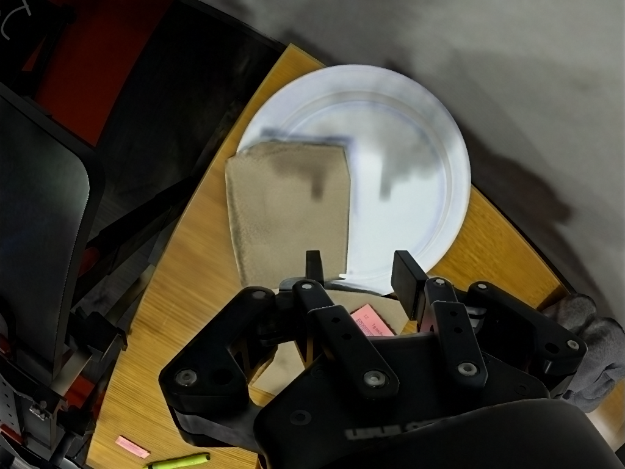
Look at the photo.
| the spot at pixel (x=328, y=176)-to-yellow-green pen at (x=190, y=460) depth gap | 130 mm |
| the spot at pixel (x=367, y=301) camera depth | 265 mm |
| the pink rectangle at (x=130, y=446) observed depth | 352 mm |
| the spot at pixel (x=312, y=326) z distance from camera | 97 mm |
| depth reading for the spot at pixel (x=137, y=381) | 302 mm |
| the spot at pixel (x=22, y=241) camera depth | 147 mm |
